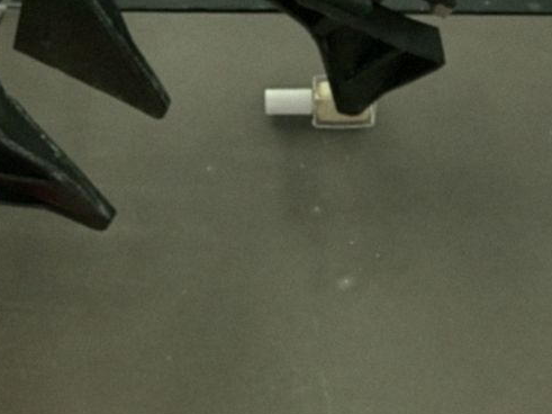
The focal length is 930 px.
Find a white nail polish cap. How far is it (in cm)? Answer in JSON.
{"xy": [293, 98], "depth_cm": 56.1}
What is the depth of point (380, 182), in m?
0.545
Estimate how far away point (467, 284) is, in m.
0.500
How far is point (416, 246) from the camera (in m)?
0.516
